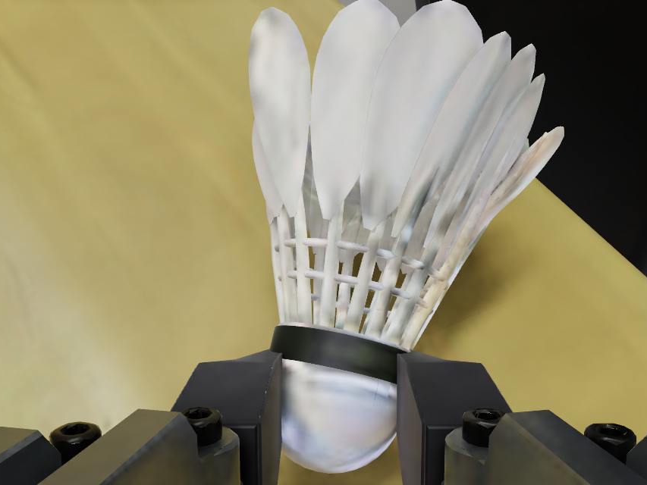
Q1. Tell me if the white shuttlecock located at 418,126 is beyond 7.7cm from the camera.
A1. Yes.

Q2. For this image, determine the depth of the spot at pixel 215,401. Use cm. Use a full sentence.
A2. The depth of the spot at pixel 215,401 is 9.9cm.

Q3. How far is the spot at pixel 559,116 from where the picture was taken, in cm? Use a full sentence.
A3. Relative to the camera, the spot at pixel 559,116 sits at a depth of 31.5cm.

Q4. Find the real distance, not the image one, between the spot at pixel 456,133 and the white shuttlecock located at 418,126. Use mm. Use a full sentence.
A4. The vector from the spot at pixel 456,133 to the white shuttlecock located at 418,126 has a length of 7mm.

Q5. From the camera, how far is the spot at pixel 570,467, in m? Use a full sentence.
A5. The distance between the lens and the spot at pixel 570,467 is 0.060m.

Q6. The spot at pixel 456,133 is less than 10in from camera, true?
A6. Yes.

